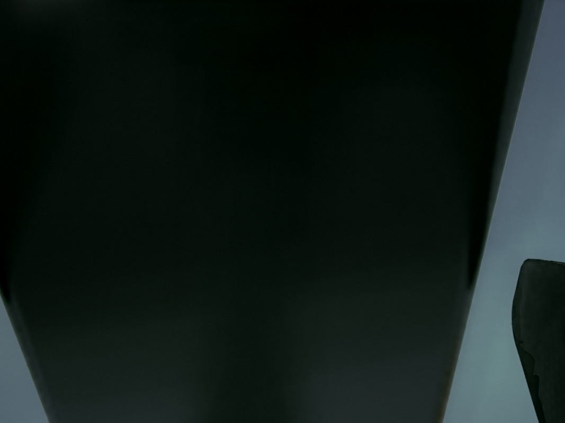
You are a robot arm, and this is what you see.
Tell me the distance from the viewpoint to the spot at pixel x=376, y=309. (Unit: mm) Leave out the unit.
110

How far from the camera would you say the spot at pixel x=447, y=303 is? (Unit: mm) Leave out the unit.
110

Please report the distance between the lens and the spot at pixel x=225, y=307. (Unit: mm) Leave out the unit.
110

